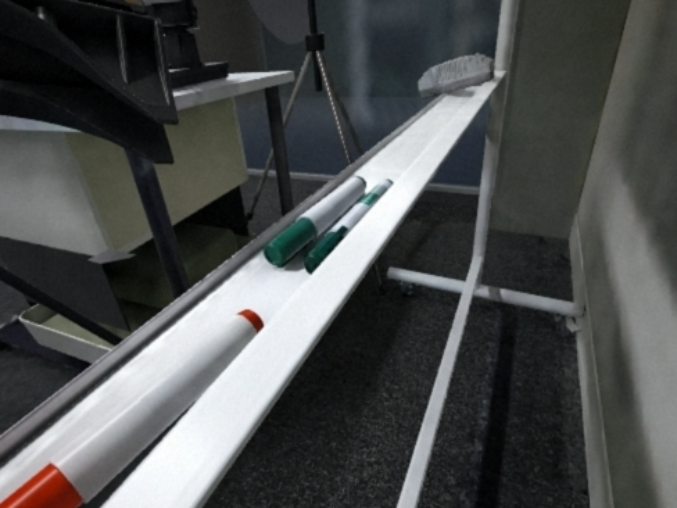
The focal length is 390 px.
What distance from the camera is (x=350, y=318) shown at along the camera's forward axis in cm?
122.7

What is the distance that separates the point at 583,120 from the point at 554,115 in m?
0.092

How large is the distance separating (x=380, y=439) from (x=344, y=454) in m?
0.087

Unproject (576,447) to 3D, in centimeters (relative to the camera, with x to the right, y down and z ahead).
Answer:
(49.8, 40.6, 81.6)

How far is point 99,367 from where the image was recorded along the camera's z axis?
179mm

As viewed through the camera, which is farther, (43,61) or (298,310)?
(43,61)

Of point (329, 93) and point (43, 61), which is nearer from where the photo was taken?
point (43, 61)

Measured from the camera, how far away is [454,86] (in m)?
0.748

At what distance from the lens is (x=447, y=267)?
1.438m

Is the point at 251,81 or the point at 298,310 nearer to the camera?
the point at 298,310

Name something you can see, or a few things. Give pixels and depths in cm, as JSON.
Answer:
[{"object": "marker", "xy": [185, 379], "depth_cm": 15.7}]

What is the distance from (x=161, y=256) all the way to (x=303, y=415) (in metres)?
0.506

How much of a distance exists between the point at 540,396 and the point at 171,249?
891mm

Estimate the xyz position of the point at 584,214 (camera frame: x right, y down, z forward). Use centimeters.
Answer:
(83.8, -13.5, 132.2)

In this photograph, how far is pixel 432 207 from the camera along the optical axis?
74.94 inches

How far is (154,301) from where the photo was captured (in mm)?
987

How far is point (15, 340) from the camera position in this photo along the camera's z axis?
3.768 ft

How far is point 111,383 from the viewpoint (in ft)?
0.579
